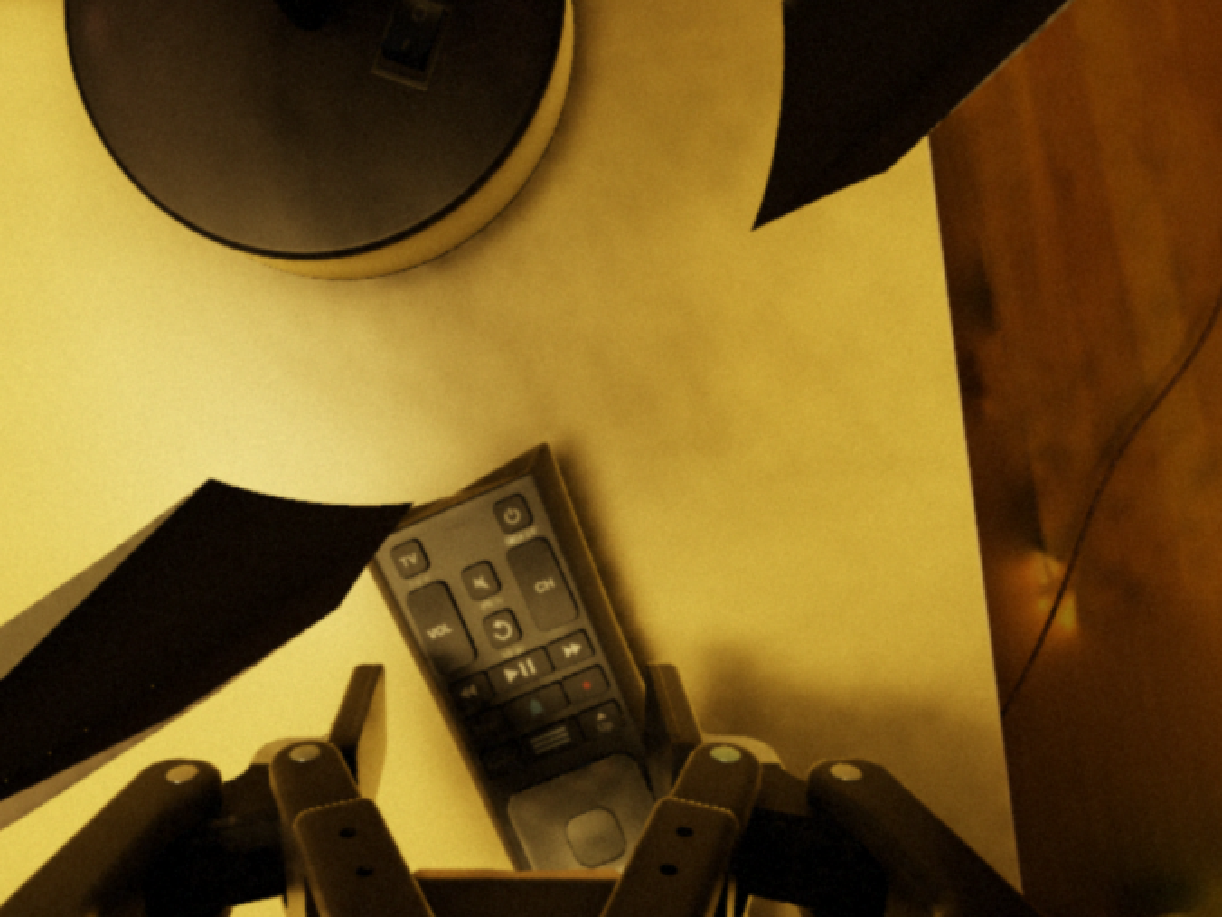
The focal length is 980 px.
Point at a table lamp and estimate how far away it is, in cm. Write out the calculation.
Position in the image: (396, 103)
Endpoints: (65, 31), (574, 31)
Size in the image = 574 - 65 = 509 px
Actual size ~ 11.9 cm
Distance = focal length * actual size / size in the image = 980 * 11.9 / 509 = 22.9 cm
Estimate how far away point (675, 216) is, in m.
0.244
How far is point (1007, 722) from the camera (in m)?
1.281
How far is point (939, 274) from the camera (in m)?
0.238
